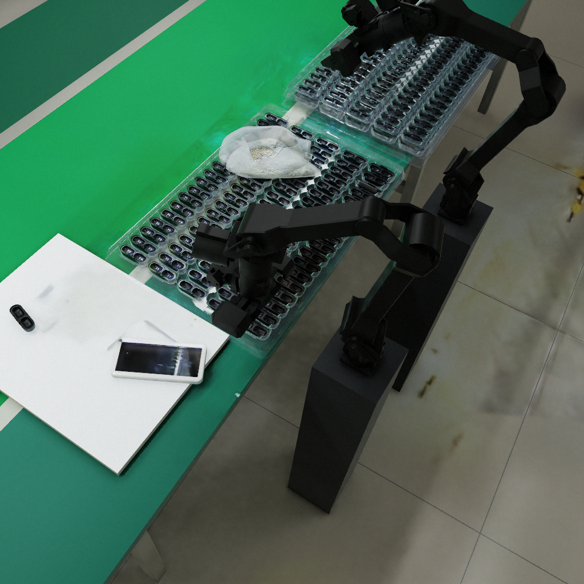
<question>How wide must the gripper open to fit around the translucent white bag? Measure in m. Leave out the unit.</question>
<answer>0.21</answer>
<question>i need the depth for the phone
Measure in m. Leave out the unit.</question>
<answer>1.13</answer>
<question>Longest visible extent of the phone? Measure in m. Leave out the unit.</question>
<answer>0.17</answer>
